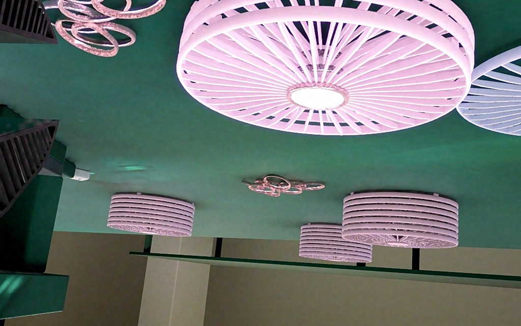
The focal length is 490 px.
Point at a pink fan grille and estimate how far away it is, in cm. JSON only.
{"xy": [375, 86], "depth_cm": 23.1}
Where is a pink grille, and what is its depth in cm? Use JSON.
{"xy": [169, 230], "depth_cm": 78.7}
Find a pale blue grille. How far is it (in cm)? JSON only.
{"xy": [494, 103], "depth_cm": 28.1}
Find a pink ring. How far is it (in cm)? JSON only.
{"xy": [104, 54], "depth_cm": 26.0}
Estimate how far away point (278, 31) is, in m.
0.210
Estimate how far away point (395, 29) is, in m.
0.181
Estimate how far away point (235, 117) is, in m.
0.298
